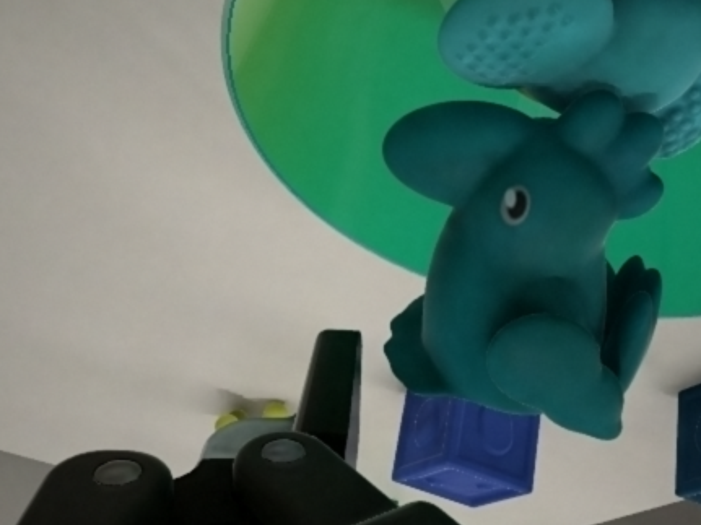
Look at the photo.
- which is deeper the spot at [430, 376] or the spot at [303, 473]
- In terms of distance to the camera, between the spot at [430, 376] and the spot at [303, 473] the larger belongs to the spot at [430, 376].
- How far away does the spot at [592, 111] sit from the point where this was shot?
- Relative to the camera, the spot at [592, 111] sits at a depth of 18.0 cm.
- distance camera the spot at [47, 122]
- The depth of the spot at [47, 122] is 36.6 cm.
- So how far away from us is the spot at [433, 486] in this picture?
- From the lens, the spot at [433, 486] is about 50.5 cm away.
- Can you see whether the spot at [370, 311] or the spot at [98, 77] is farther from the camera?
- Between the spot at [370, 311] and the spot at [98, 77], the greater distance from the camera belongs to the spot at [370, 311].
- Give me the direct distance from the spot at [433, 486] to the spot at [592, 111].
- From the spot at [433, 486] to the spot at [592, 111] it is 35.7 cm.
